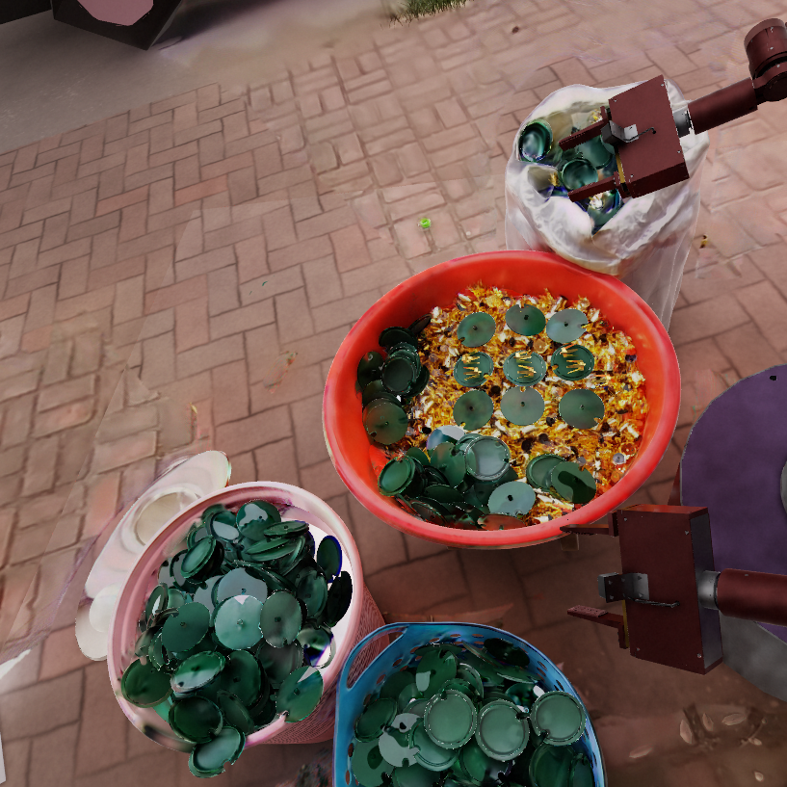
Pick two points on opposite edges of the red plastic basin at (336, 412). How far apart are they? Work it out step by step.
Actual size ≈ 59.6 cm
Edge pixels: (321, 411), (680, 387)
Size in the image = sqrt((680 - 321)^2 + (411 - 387)^2) = 360 px
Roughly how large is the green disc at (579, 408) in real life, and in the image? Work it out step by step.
Actual size ≈ 7.8 cm
Edge pixels: (558, 408), (604, 408)
Size in the image = 604 - 558 = 46 px
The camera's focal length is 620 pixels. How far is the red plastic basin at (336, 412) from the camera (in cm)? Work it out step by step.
Depth = focal length * actual size / size in the image = 620 * 59.6 / 360 = 102.6 cm
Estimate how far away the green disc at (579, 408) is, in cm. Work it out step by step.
Depth = focal length * actual size / size in the image = 620 * 7.8 / 46 = 105.1 cm
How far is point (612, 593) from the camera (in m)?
0.66
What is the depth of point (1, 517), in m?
1.68
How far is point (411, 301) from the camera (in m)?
1.23
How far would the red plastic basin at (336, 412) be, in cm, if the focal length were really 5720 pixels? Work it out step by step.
Depth = focal length * actual size / size in the image = 5720 * 59.6 / 360 = 947.0 cm
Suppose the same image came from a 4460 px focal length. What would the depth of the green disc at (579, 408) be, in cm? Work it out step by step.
Depth = focal length * actual size / size in the image = 4460 * 7.8 / 46 = 756.3 cm
